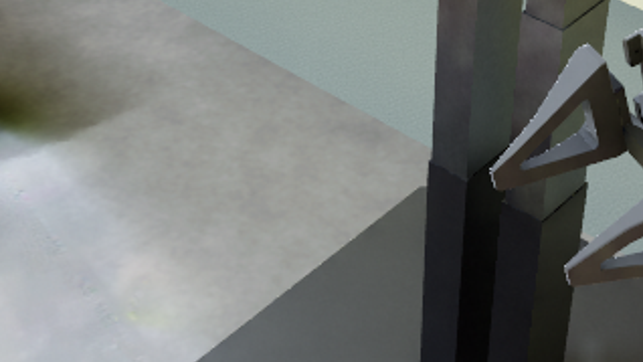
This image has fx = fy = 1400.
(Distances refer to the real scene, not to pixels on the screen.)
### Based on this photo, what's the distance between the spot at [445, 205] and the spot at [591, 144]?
It comes to 0.75 m.

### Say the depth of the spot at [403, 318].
Maybe 1.75 m.

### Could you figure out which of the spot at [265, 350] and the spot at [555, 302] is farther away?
The spot at [265, 350] is further away.

